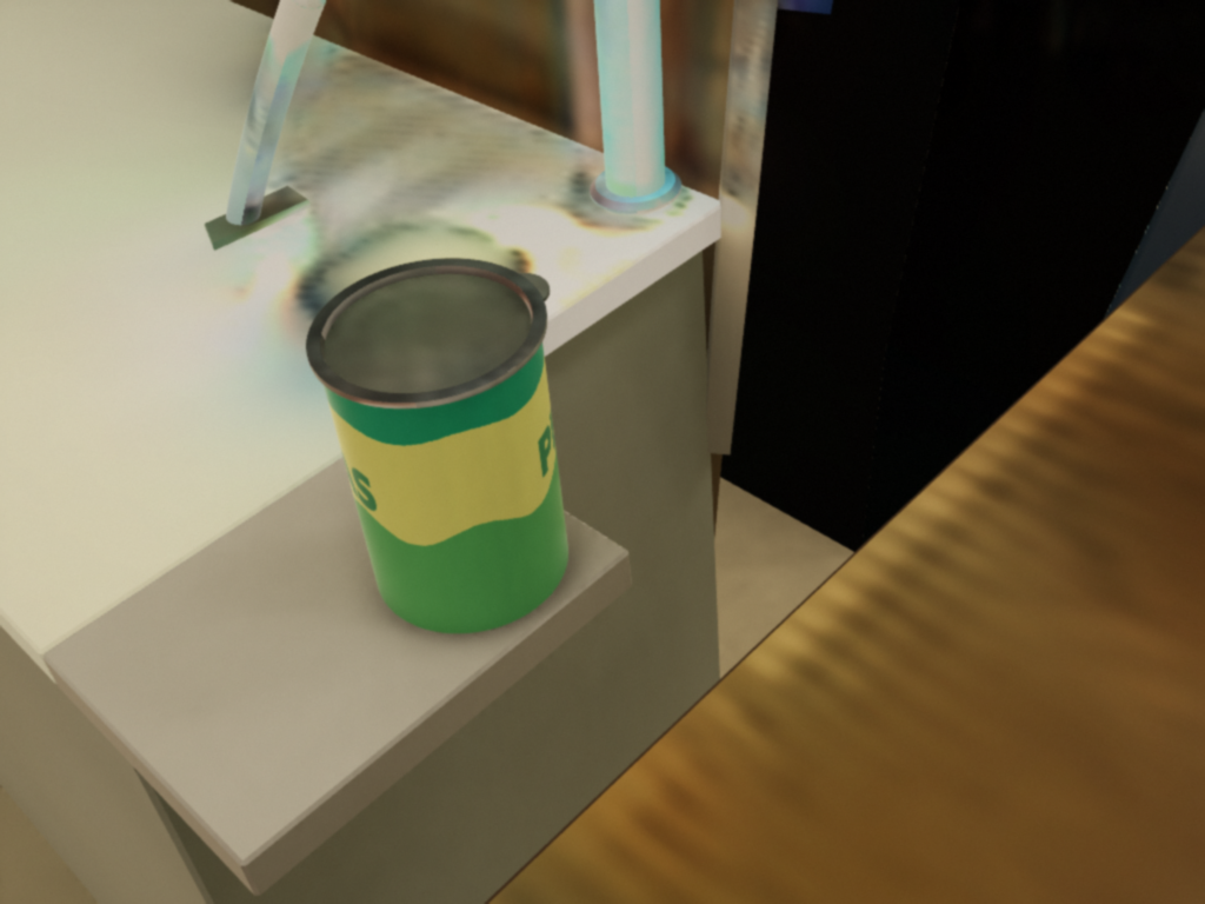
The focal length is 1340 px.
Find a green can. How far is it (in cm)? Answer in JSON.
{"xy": [468, 365], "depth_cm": 31.4}
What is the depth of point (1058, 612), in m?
0.128
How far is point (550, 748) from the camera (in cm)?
61.1
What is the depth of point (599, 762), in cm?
65.2
